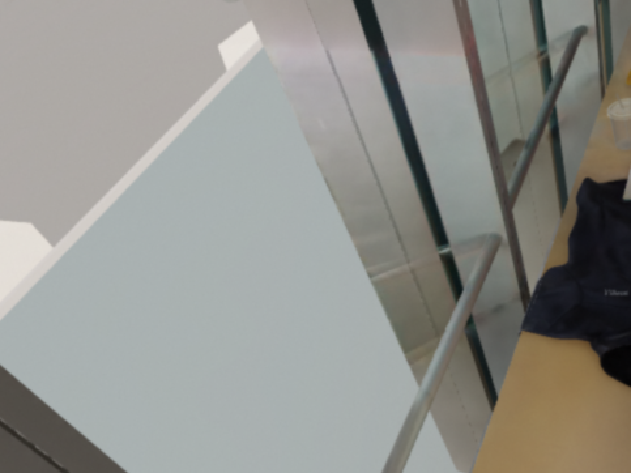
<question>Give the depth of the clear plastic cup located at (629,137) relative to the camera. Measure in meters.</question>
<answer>In camera coordinates, the clear plastic cup located at (629,137) has a depth of 1.69m.</answer>
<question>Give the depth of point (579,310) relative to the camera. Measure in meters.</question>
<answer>In camera coordinates, point (579,310) has a depth of 1.34m.</answer>
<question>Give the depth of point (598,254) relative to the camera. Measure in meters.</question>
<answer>In camera coordinates, point (598,254) has a depth of 1.44m.</answer>
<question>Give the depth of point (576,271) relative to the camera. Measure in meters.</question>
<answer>In camera coordinates, point (576,271) has a depth of 1.42m.</answer>
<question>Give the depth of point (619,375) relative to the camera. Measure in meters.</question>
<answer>In camera coordinates, point (619,375) has a depth of 1.22m.</answer>
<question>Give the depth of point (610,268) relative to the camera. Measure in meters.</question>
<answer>In camera coordinates, point (610,268) has a depth of 1.40m.</answer>
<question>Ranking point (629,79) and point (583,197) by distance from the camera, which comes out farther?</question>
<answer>Of point (629,79) and point (583,197), the more distant from the viewpoint is point (629,79).</answer>
